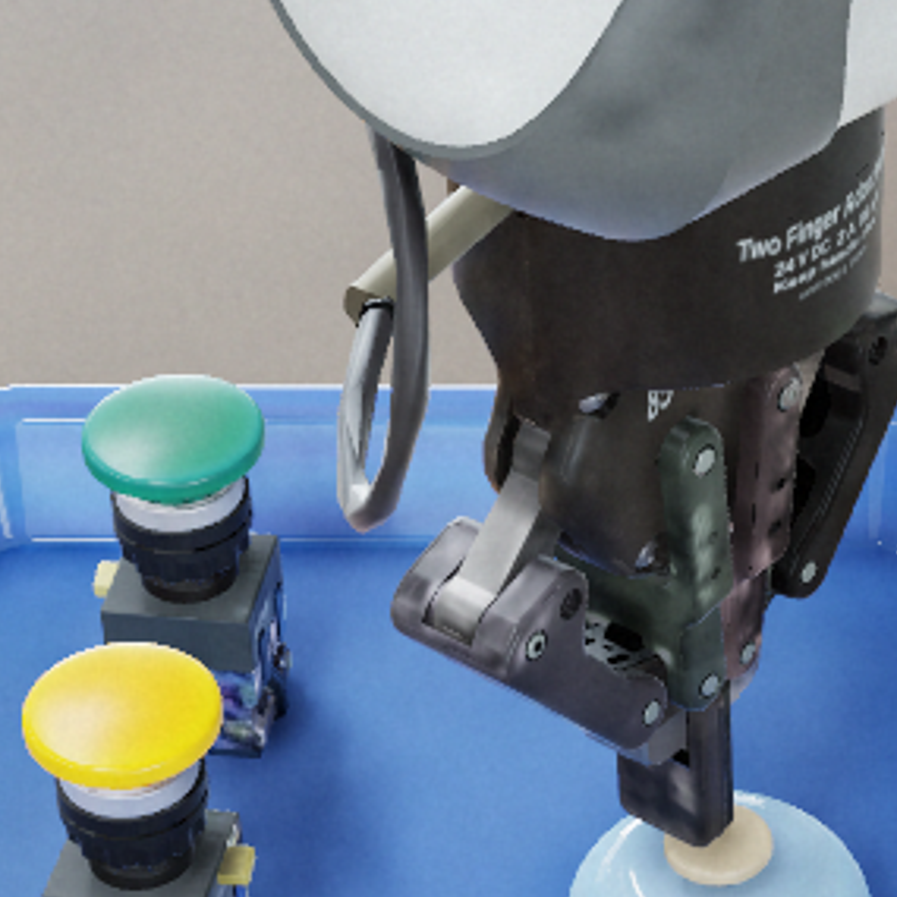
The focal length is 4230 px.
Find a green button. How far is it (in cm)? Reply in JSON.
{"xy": [168, 586], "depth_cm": 87.8}
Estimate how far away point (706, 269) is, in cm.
69.2
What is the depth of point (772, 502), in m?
0.761
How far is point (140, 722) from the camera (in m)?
0.791
